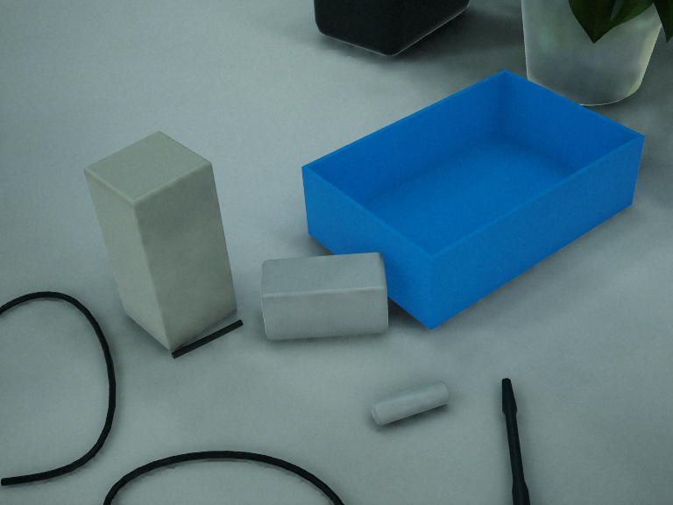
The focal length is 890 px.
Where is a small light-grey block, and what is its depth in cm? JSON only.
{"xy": [357, 283], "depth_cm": 61.4}
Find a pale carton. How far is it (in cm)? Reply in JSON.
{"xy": [162, 265], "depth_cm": 59.1}
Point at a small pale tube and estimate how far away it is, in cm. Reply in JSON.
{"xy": [387, 415], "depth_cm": 56.6}
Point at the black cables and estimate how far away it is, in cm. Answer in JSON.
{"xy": [166, 462], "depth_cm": 55.8}
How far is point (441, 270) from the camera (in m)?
0.608
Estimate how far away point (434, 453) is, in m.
0.556
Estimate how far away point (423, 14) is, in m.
0.949
